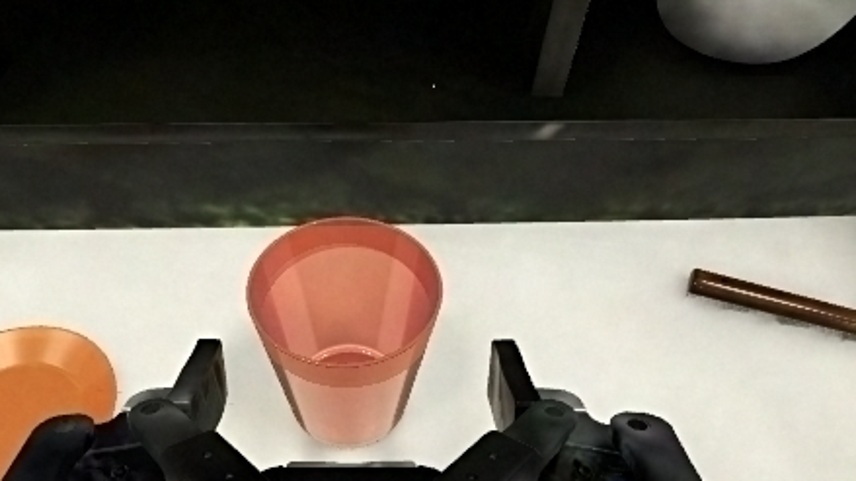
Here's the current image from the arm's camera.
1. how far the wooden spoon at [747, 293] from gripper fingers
0.239 metres.
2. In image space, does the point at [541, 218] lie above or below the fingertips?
Above.
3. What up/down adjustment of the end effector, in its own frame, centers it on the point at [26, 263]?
0.023 metres down.
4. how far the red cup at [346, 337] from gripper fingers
0.097 metres.
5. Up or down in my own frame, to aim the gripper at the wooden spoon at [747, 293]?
Down.
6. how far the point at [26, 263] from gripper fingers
0.244 metres.
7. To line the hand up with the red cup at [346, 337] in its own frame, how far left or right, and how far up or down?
0.008 metres left, 0.042 metres down.
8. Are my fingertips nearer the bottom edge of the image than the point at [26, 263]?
Yes.
